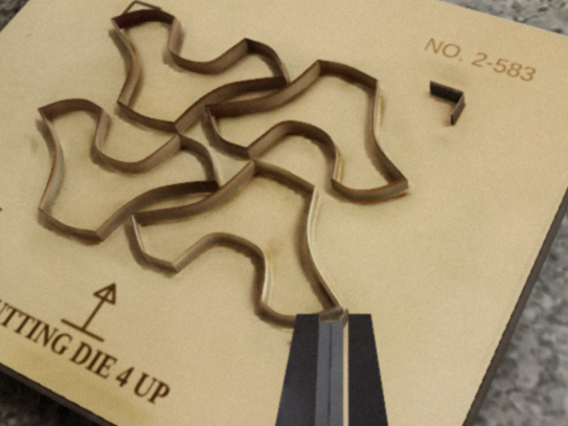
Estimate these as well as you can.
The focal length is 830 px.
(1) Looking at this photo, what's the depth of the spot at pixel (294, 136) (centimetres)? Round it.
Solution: About 26 cm
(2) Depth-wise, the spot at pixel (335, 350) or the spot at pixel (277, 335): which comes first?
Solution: The spot at pixel (335, 350)
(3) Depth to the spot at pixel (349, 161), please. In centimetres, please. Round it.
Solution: About 25 cm
